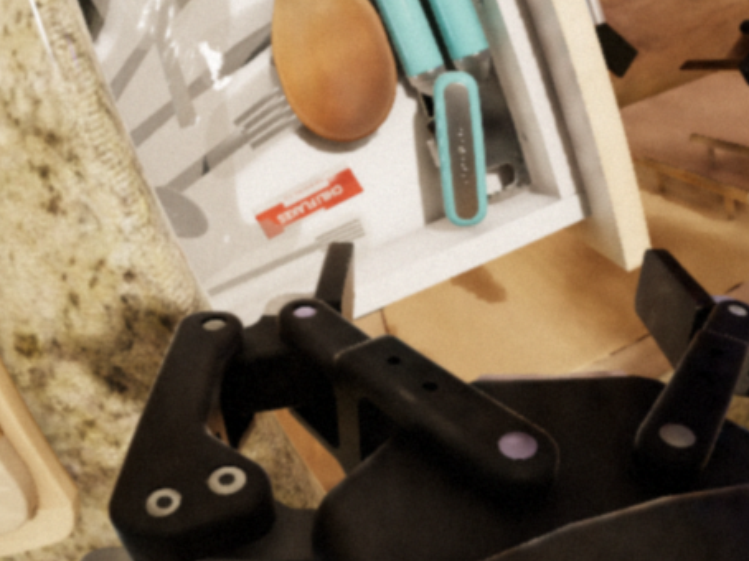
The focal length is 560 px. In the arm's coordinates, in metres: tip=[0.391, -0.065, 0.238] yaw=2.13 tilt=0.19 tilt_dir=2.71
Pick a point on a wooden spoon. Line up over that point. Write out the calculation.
Wooden spoon: at (339, 25)
Where the gripper would land: (407, 162)
Error right in the image ≈ -0.043 m
Error up in the image ≈ 0.081 m
Image right, in the arm's axes = (cos(yaw), sin(yaw)) = (cos(2.13), sin(2.13)) = (-0.531, 0.848)
Image up, in the arm's axes = (-sin(yaw), cos(yaw)) = (-0.848, -0.531)
Move = error right × image right + error up × image up = -0.043 × (-0.531, 0.848) + 0.081 × (-0.848, -0.531) = (-0.046, -0.079) m
New position = tip + move = (0.391, -0.065) + (-0.046, -0.079) = (0.345, -0.144) m
Length of the move = √((-0.046)² + (-0.079)²) = 0.091 m
Lined up before the move (within 0.02 m)? 0.091 ≥ 0.02, so no
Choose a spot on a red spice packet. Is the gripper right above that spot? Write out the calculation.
Red spice packet: at (299, 198)
Where the gripper would land: (407, 162)
Error right in the image ≈ -0.066 m
Error up in the image ≈ -0.022 m
Image right, in the arm's axes = (cos(yaw), sin(yaw)) = (cos(2.13), sin(2.13)) = (-0.531, 0.848)
Image up, in the arm's axes = (-sin(yaw), cos(yaw)) = (-0.848, -0.531)
Move = error right × image right + error up × image up = -0.066 × (-0.531, 0.848) + (-0.022) × (-0.848, -0.531) = (0.054, -0.044) m
New position = tip + move = (0.391, -0.065) + (0.054, -0.044) = (0.445, -0.109) m
Length of the move = √(0.054² + (-0.044)²) = 0.070 m
Lined up (within 0.02 m)? 0.070 ≥ 0.02, so no
